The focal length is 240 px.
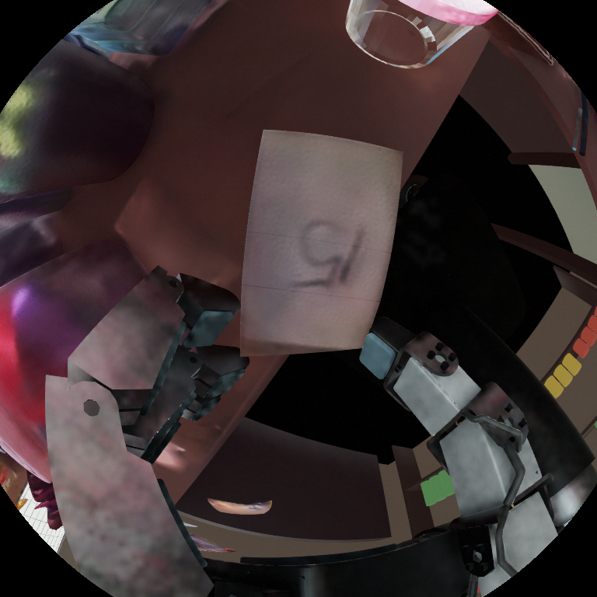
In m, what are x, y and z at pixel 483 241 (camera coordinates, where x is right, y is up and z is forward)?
(0.489, 0.151, 0.496)

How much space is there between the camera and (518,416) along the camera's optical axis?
6.1 centimetres

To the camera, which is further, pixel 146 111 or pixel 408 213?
pixel 408 213

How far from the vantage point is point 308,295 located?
0.353ft

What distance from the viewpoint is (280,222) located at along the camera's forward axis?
95 mm

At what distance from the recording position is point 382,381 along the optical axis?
69.5cm

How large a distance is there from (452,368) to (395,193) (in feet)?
0.26

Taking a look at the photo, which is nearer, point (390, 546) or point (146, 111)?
point (390, 546)

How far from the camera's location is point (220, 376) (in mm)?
112

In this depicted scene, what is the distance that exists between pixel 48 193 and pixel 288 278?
0.26m

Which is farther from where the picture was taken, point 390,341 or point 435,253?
point 435,253

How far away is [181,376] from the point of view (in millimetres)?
93

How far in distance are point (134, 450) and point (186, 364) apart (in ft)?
0.15

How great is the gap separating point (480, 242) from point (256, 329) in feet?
2.12

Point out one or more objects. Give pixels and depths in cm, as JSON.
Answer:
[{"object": "rectangular card", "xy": [303, 298], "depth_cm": 10.9}]

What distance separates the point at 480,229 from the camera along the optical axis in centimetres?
48.4

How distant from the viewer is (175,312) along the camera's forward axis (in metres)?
0.08

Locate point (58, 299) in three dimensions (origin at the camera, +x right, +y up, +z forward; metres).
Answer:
(-0.153, -0.001, 0.101)
